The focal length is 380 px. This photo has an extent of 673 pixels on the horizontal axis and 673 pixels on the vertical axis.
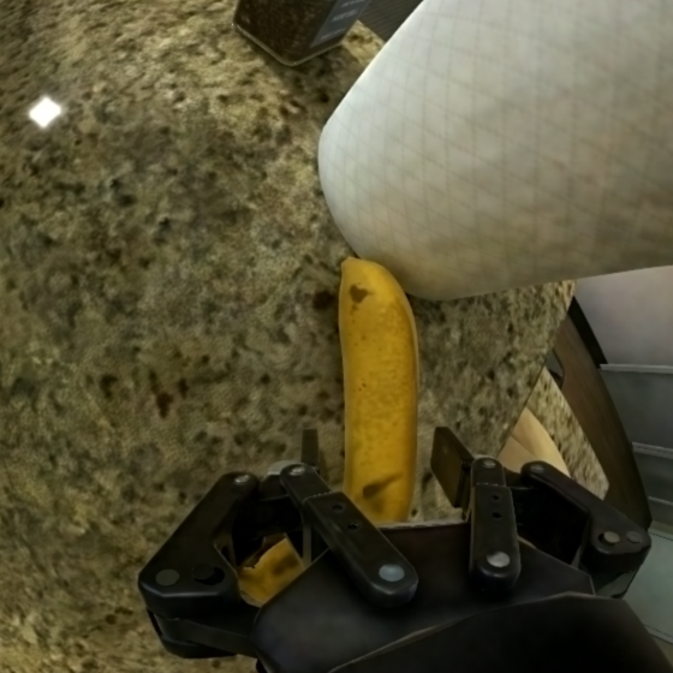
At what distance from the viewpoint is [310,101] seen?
190 millimetres

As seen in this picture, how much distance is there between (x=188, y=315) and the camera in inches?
6.23

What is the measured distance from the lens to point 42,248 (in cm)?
13.1

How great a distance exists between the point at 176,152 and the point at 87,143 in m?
0.047

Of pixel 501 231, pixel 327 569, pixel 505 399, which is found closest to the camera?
pixel 327 569

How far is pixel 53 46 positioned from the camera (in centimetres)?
12.9

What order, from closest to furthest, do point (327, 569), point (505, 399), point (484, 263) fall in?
point (327, 569) < point (484, 263) < point (505, 399)

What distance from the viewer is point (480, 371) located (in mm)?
226

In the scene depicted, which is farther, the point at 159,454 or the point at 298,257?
the point at 298,257

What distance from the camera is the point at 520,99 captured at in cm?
7.8

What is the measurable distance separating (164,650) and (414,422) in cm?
18.3

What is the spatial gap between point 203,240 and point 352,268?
0.228 ft

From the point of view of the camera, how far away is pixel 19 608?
106 millimetres

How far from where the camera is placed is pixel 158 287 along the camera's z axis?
6.04 inches

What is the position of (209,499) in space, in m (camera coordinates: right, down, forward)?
(-0.037, 0.047, 0.098)

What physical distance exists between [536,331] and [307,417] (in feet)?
0.605

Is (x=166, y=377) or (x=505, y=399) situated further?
(x=505, y=399)

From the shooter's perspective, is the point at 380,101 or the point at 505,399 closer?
the point at 380,101

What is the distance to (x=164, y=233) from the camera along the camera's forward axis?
0.155 meters

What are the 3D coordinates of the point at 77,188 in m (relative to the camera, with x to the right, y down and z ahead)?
(-0.118, -0.074, 0.139)

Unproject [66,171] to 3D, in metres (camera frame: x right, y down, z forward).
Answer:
(-0.125, -0.084, 0.136)

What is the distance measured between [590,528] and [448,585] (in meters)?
0.050
